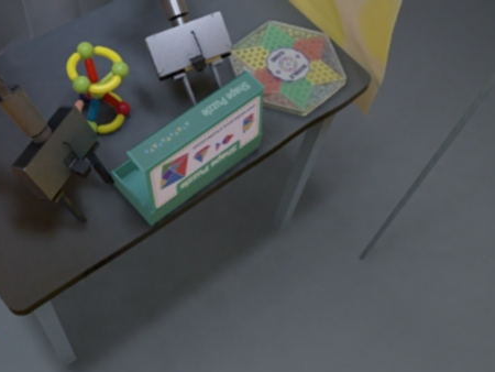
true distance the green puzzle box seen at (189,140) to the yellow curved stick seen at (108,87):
21.2 centimeters.
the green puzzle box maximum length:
33.9 centimeters.
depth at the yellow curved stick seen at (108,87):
117.7 centimeters.
